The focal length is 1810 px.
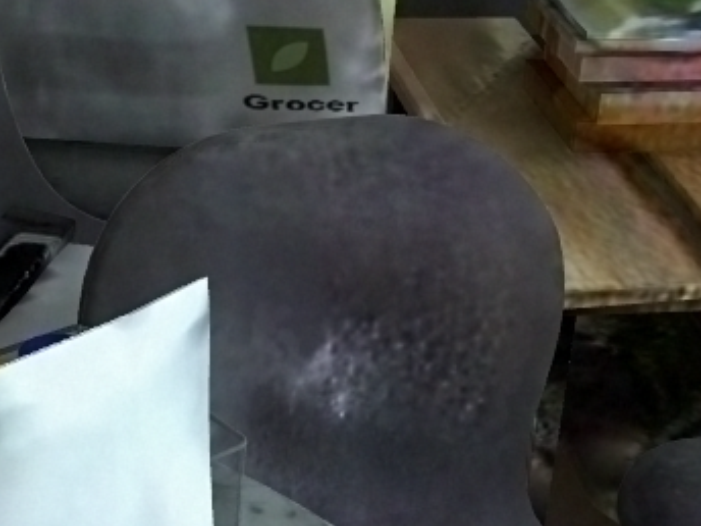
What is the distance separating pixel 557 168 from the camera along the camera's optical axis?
2.296 meters

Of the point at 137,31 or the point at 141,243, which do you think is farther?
the point at 137,31

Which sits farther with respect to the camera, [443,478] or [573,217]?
[573,217]

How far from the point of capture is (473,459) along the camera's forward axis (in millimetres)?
1561

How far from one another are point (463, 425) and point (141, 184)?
1.202 feet

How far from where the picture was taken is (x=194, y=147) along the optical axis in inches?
55.28

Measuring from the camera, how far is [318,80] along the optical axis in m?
2.156

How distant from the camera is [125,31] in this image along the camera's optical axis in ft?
6.947

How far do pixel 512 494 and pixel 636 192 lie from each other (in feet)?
2.537

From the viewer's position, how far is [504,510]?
1.556 m

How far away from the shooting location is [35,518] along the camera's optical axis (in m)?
0.774

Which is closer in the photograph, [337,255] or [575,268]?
[337,255]

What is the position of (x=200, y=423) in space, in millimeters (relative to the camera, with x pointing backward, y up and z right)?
(-840, -75, -70)

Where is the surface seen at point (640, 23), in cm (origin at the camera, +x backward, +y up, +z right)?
(-231.7, 30.5, 37.0)

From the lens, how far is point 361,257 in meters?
1.484

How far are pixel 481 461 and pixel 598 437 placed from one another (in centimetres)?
88.4

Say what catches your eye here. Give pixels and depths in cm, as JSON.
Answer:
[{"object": "book", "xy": [651, 9], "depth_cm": 236.9}]

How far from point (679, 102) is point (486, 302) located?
0.899 meters
